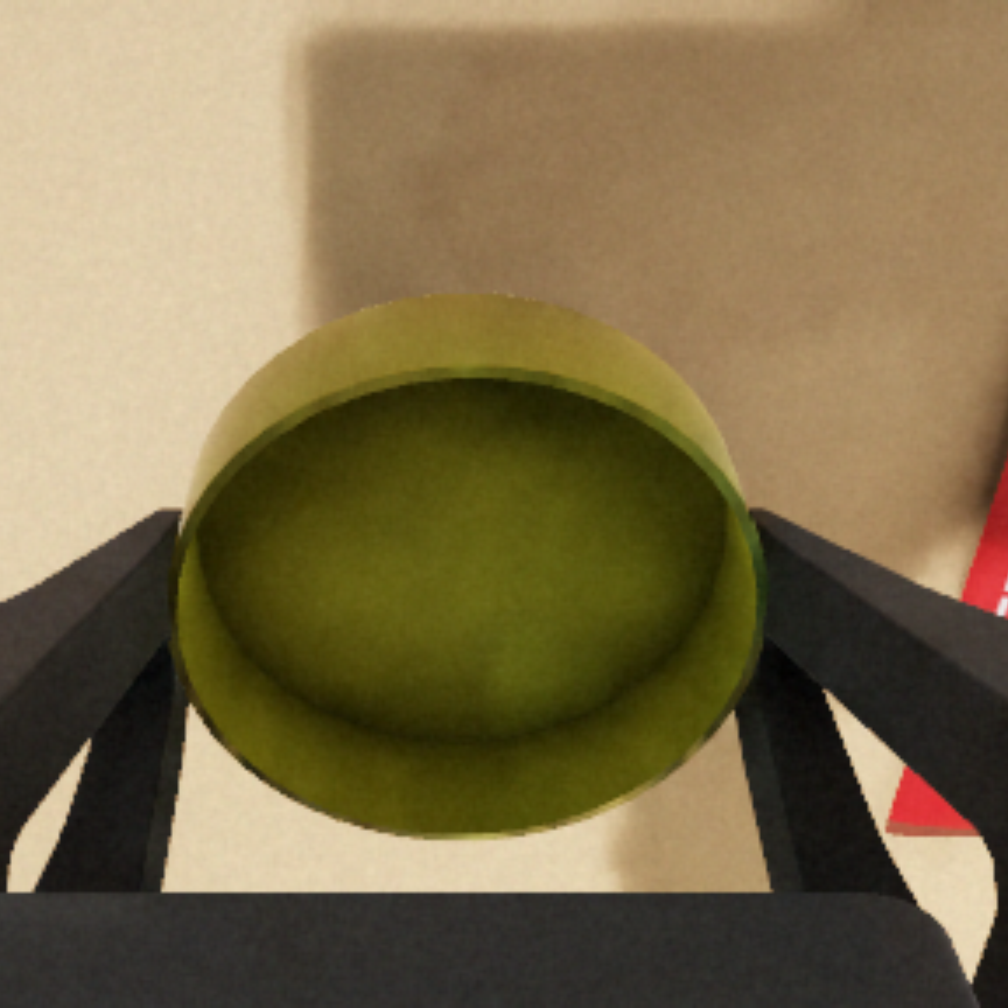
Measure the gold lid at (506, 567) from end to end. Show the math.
Actual size ≈ 5.8 cm
Edges: (168, 567), (766, 567)
Size in pixels = 766 − 168 = 598 px
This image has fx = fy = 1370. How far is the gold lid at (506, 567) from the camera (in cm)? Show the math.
Depth = focal length × actual size / size in pixels = 1370 × 5.8 / 598 = 13.3 cm
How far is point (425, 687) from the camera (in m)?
0.153
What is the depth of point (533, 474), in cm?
13.7
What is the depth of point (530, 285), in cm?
19.0
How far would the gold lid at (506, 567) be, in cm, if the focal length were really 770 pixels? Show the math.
Depth = focal length × actual size / size in pixels = 770 × 5.8 / 598 = 7.5 cm
